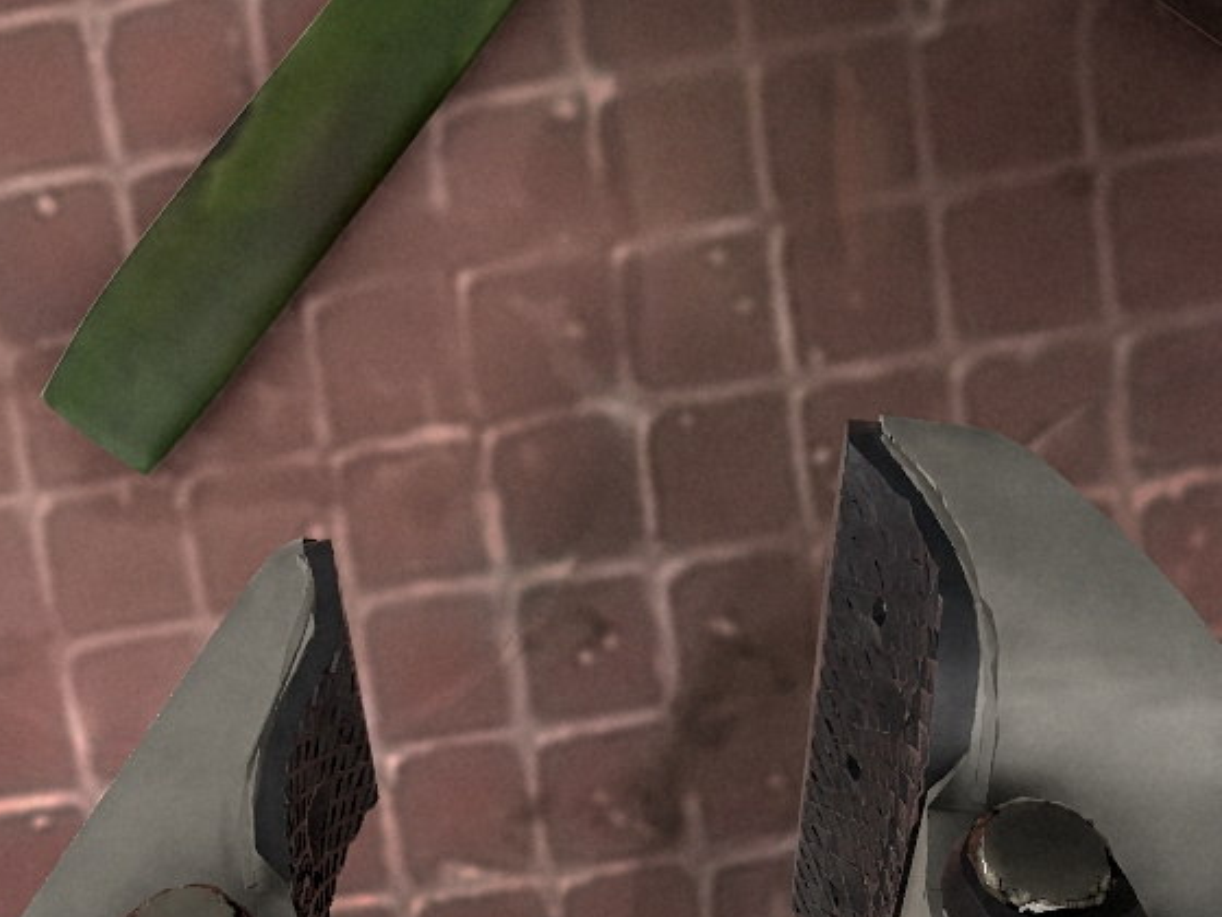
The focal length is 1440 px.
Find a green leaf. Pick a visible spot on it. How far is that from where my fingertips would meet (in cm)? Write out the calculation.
Where the fingertips would meet: pixel (580, 547), depth ~ 13.5 cm
Green leaf: pixel (332, 134), depth ~ 20.4 cm
Ahead = object depth - fingertip depth = 20.4 - 13.5 = 6.9 cm
Right of the fingertips ~ -3.2 cm
Down from the fingertips ~ -6.1 cm
Straight-line distance = sqrt(ahead**2 + right**2 + down**2) = sqrt(6.9**2 + (-3.2)**2 + (-6.1)**2) = 9.7 cm
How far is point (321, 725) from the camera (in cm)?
11.3
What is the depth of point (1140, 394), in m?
0.207
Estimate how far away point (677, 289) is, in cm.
20.9
